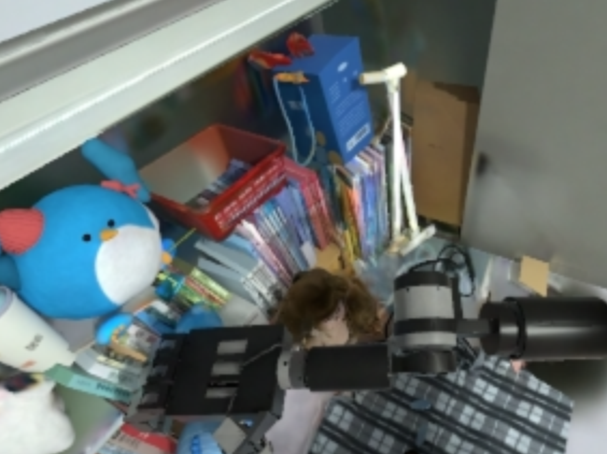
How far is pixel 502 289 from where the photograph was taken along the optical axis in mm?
813

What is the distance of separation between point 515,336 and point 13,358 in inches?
22.83

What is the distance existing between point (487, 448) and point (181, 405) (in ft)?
1.674

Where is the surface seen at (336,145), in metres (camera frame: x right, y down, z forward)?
(0.078, -0.151, 0.752)

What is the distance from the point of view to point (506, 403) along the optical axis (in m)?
0.635

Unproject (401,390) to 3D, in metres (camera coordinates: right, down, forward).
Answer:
(0.198, 0.321, 0.697)

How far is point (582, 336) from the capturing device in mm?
351

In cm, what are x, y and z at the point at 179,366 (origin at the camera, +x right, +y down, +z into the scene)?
(-13.2, 16.4, 46.2)

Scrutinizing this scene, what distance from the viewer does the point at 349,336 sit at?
0.800 m

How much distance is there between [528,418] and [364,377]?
0.451 metres

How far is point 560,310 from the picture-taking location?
36.3cm

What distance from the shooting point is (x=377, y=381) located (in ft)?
1.240

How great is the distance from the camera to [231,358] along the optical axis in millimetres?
447

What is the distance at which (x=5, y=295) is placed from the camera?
502 mm

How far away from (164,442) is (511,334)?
0.552m

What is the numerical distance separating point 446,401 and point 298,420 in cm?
28.8

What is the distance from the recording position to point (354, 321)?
2.466 feet
